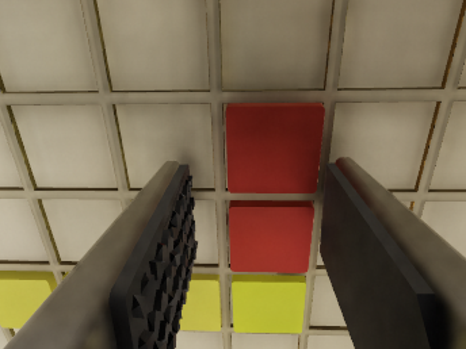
Query: Which is more close to camera, the yellow tile at (267, 295) or the red tile at (255, 146)?
Result: red tile
Query: the red tile at (255, 146) how wide
(Unit: inches) Just the number.
Result: 1.0
Query: The red tile at (255, 146) from the yellow tile at (267, 295), distance, in inches? Just the number.
Result: 2.2
Query: Is the yellow tile at (267, 295) more than 0.5 in in width?
Result: yep
